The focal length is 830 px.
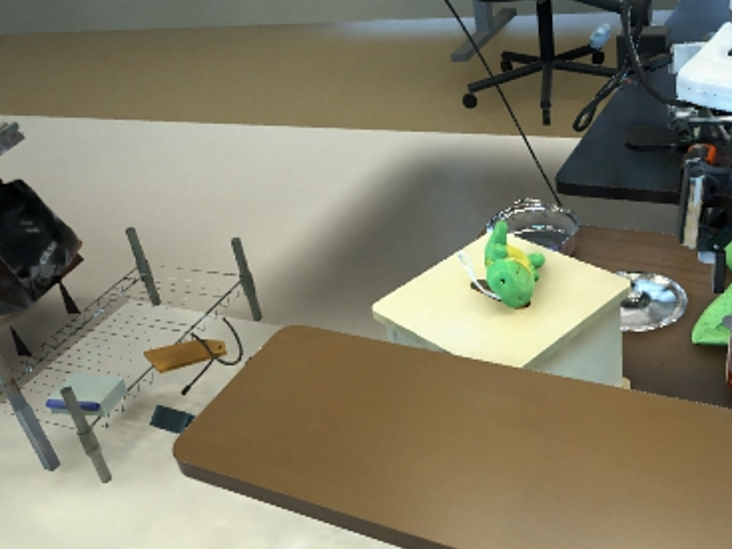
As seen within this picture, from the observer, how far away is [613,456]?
1.556 feet

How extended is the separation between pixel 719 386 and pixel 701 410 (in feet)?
0.705

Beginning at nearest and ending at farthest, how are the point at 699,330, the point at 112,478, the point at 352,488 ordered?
the point at 352,488, the point at 699,330, the point at 112,478

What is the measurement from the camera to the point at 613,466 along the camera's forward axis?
1.536 feet

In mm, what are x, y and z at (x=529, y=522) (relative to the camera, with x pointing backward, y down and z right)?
(-447, 133, 88)

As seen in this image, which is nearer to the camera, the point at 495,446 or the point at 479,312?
the point at 495,446

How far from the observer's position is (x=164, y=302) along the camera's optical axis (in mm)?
2384

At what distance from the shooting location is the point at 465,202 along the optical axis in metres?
2.587

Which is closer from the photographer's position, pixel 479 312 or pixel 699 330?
pixel 479 312

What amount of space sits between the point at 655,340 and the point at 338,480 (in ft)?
1.239

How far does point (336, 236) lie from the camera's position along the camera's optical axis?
8.346ft

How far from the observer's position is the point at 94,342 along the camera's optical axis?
7.435 feet

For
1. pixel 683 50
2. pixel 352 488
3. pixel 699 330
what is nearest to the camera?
pixel 352 488

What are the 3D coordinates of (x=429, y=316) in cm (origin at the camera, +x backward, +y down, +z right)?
(-64.8, 3.3, 5.0)

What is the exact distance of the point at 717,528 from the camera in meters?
0.422

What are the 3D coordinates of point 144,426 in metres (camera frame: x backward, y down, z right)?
(-1.918, 0.347, -0.506)

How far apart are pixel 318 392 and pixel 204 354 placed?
1330 millimetres

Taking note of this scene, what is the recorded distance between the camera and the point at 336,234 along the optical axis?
2.555 meters

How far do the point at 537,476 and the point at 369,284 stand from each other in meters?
1.803

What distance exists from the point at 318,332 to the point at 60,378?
1705mm

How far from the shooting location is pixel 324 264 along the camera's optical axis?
241.0 centimetres

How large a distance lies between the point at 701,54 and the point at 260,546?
1280mm

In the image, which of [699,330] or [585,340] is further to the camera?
[699,330]
